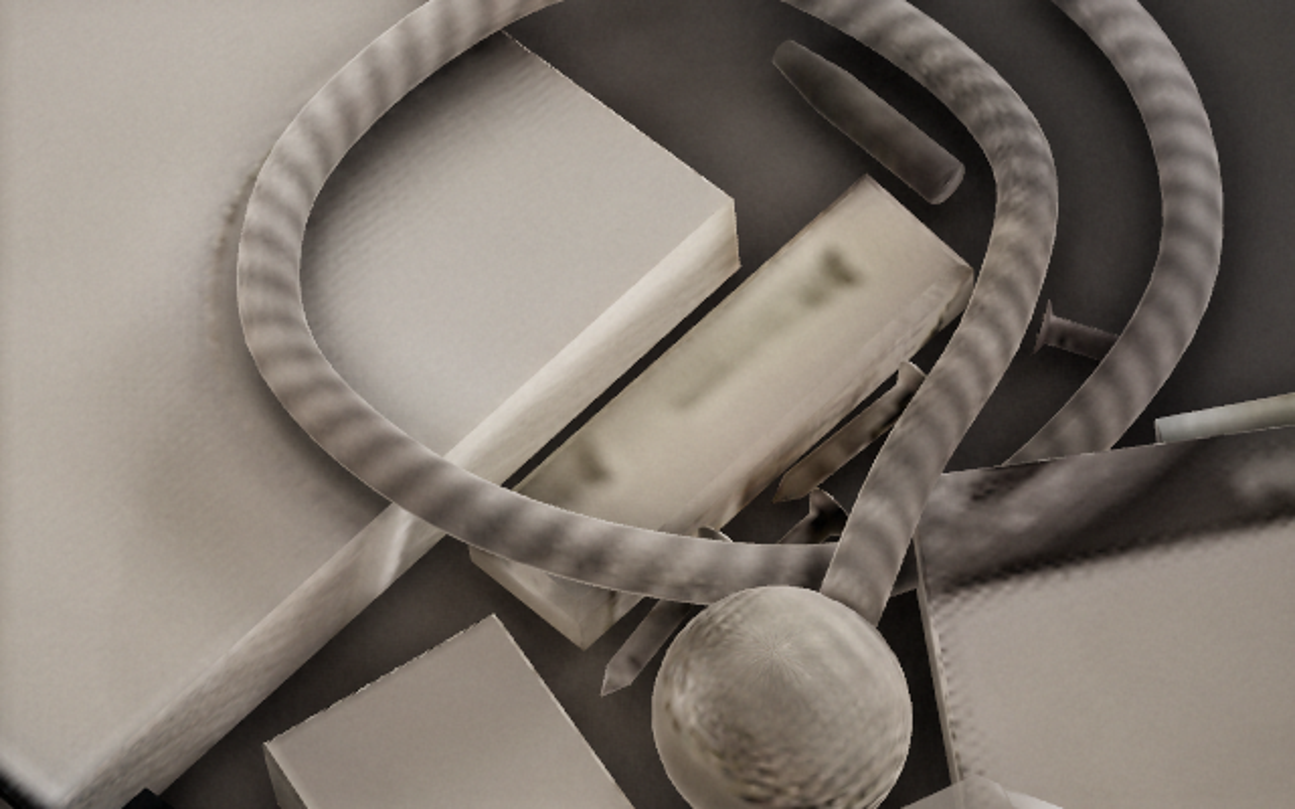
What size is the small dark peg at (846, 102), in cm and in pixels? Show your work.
Real size ≈ 2.9 cm
Opposite edges: (777, 46), (954, 190)
Size in the image = √((954 - 777)² + (190 - 46)²) = 228 px
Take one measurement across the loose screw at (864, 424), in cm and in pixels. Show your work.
Real size ≈ 2.2 cm
Opposite edges: (786, 501), (920, 371)
Size in the image = √((920 - 786)² + (501 - 371)²) = 187 px
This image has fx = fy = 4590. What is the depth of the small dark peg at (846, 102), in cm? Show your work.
Depth = focal length · real size / size in the image = 4590 · 2.9 / 228 = 58.4 cm
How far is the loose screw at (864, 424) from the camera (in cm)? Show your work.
Depth = focal length · real size / size in the image = 4590 · 2.2 / 187 = 54.0 cm
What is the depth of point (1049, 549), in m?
0.503
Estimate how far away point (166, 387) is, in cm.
52.3
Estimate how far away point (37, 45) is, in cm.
55.1
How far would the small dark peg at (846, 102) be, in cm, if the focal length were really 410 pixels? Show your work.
Depth = focal length · real size / size in the image = 410 · 2.9 / 228 = 5.2 cm
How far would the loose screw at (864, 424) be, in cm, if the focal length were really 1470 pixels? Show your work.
Depth = focal length · real size / size in the image = 1470 · 2.2 / 187 = 17.3 cm
